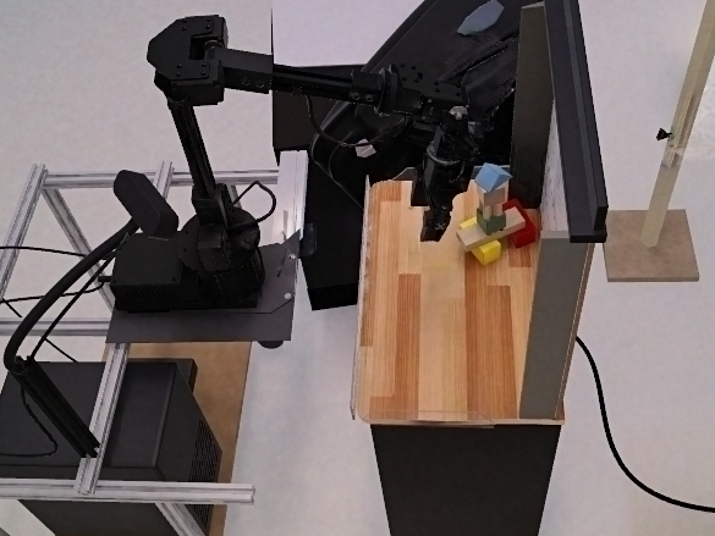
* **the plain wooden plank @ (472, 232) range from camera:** 45.9 inches.
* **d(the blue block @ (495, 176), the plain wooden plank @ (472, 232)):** 4.1 inches.
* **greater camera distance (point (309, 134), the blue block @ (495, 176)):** Point (309, 134).
